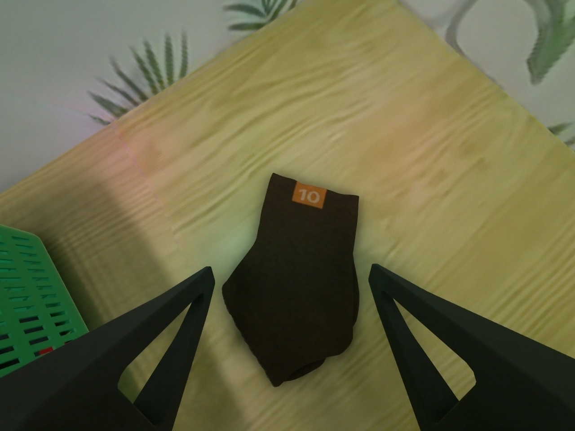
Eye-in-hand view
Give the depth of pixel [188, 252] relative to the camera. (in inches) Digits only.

6.2

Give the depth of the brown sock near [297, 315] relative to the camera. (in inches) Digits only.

5.5

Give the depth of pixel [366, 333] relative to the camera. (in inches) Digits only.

5.7

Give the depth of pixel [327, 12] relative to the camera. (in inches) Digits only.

8.2

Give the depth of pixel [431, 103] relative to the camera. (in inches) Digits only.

7.3

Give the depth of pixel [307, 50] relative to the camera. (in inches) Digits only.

7.8

